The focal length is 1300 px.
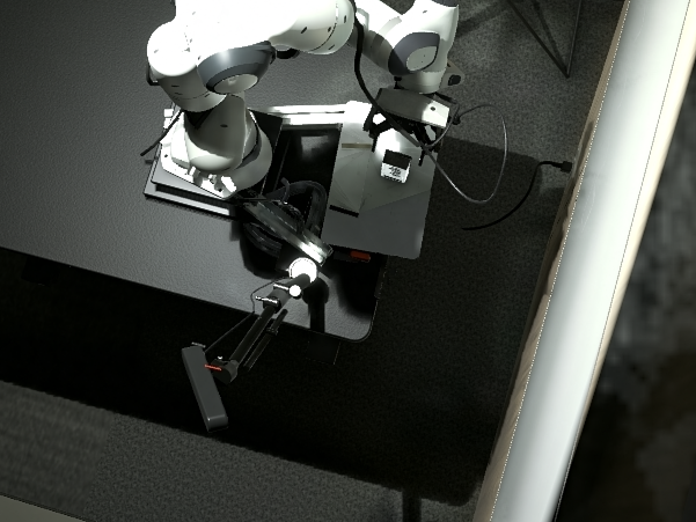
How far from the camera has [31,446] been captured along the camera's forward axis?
3.531m

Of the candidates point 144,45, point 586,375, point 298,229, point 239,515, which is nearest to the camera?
point 586,375

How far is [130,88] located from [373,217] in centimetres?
60.4

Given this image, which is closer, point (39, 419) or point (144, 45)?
point (144, 45)

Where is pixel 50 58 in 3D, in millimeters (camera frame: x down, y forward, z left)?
(-434, 2790, 637)

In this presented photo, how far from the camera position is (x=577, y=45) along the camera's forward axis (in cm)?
367.2

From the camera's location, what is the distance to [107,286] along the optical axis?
360.7 centimetres

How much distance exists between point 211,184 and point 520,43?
4.525 feet

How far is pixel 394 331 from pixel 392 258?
0.663ft

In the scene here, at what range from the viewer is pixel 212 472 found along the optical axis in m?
3.491

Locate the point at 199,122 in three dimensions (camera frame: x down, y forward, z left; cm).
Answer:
(-23.8, 223.5, 25.4)

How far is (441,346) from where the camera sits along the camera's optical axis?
11.565 feet

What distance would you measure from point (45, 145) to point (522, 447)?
1.231 meters

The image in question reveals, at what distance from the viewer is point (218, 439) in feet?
11.509

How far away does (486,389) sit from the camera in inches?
137.63

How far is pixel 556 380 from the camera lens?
1830 millimetres

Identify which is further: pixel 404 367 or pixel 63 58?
pixel 404 367
